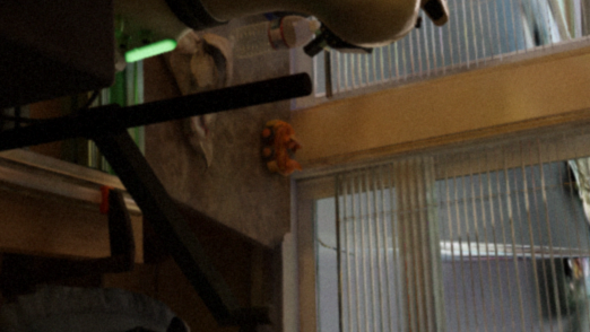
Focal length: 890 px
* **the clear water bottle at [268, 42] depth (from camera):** 5.8 feet
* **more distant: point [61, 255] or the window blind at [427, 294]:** the window blind at [427, 294]
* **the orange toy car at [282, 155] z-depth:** 6.2 feet
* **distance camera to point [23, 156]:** 3.0 feet
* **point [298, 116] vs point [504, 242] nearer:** point [504, 242]
